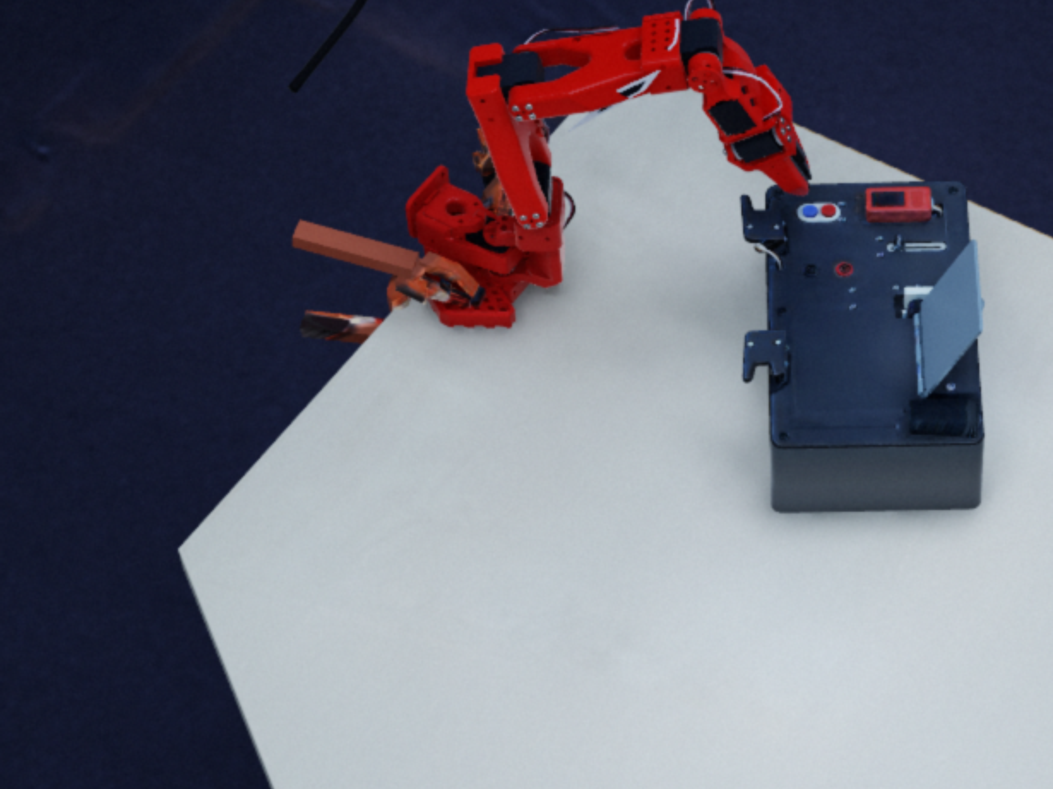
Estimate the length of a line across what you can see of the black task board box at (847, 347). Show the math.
Real size ~ 17.6 cm
Opposite edges: (743, 348), (977, 346)
Apparent size = sqrt((977 - 743)**2 + (348 - 346)**2) = 234 px
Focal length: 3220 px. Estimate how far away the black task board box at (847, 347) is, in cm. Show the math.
Depth = focal length * real size / apparent size = 3220 * 17.6 / 234 = 242.2 cm
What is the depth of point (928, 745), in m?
2.25
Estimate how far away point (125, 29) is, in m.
3.75
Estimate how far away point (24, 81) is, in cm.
370.9
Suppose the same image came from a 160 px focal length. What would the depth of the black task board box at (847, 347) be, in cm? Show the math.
Depth = focal length * real size / apparent size = 160 * 17.6 / 234 = 12.0 cm
